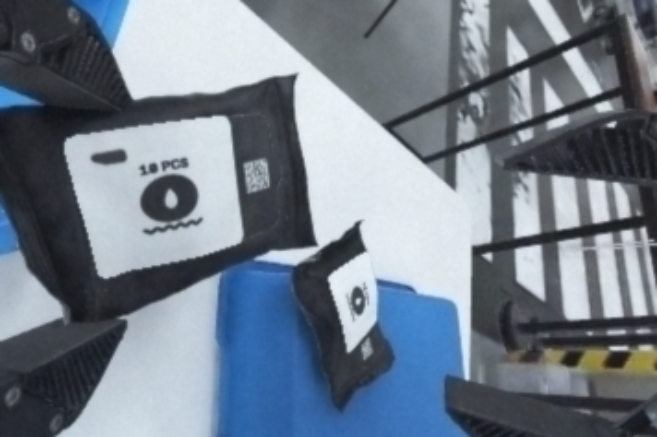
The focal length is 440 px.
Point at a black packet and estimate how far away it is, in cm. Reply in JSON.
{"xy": [157, 161], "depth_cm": 16.3}
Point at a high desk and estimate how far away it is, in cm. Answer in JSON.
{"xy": [639, 78], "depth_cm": 125.0}
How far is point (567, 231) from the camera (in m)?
1.704
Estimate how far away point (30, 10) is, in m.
0.111
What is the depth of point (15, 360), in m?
0.124
